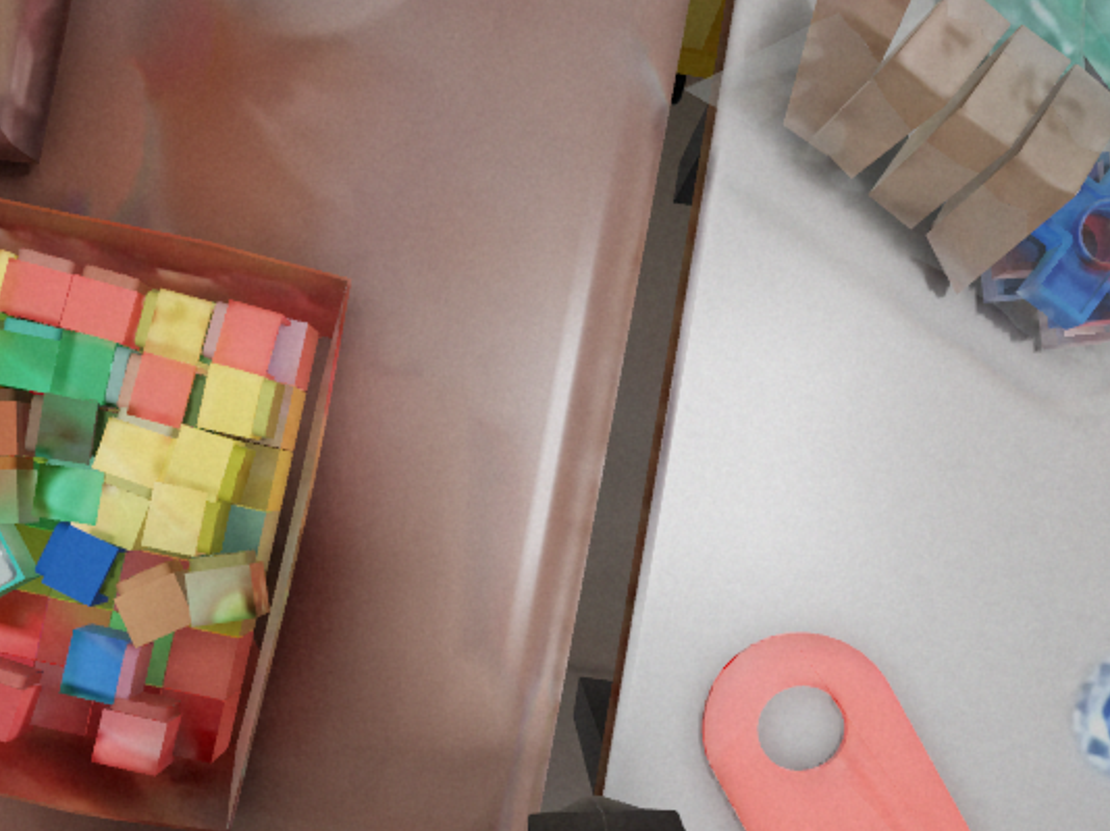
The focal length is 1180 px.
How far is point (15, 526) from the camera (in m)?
0.28
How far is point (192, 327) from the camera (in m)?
0.27
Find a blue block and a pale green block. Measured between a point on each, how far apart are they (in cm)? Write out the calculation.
Blue block: at (109, 669), depth: about 27.0 cm
Pale green block: at (231, 591), depth: about 27.1 cm
Gap in the image plane: about 3.3 cm
Depth gap = 27.1 - 27.0 = 0.1 cm
Total distance = sqrt(gap in the image plane^2 + depth gap^2) = sqrt(3.3^2 + 0.1^2) = 3.3 cm
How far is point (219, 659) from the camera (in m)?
0.28
